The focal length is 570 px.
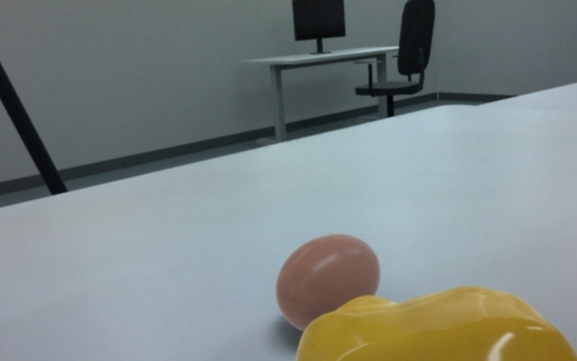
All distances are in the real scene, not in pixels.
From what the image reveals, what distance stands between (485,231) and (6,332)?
296 millimetres

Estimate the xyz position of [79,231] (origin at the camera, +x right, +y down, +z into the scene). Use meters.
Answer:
(-0.166, 0.040, 0.453)

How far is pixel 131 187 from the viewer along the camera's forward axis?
22.61 inches

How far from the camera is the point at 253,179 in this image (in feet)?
1.865

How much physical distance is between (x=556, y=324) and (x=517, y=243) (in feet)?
0.334

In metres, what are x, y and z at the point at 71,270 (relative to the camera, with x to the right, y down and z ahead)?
(-0.142, 0.059, 0.375)

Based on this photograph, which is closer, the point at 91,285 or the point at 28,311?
the point at 28,311

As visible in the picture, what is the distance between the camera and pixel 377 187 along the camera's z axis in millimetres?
503

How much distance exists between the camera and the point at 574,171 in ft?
1.649

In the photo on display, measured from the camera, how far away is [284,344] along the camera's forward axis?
0.265 m

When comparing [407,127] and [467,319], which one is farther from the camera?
[407,127]

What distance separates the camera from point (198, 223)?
0.448m

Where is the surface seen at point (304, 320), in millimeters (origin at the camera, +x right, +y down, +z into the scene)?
(7, 63, 253)

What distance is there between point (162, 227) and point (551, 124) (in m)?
0.525

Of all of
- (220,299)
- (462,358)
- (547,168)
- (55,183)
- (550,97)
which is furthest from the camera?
(550,97)

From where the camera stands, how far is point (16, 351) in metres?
0.280

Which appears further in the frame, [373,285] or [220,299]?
[220,299]

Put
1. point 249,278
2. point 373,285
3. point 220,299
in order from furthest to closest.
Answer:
point 249,278 > point 220,299 > point 373,285

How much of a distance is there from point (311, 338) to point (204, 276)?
0.208 metres

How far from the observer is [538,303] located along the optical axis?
0.922 feet

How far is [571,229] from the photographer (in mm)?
371

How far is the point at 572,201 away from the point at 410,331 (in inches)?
13.69

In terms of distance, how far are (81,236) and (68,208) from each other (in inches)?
3.54
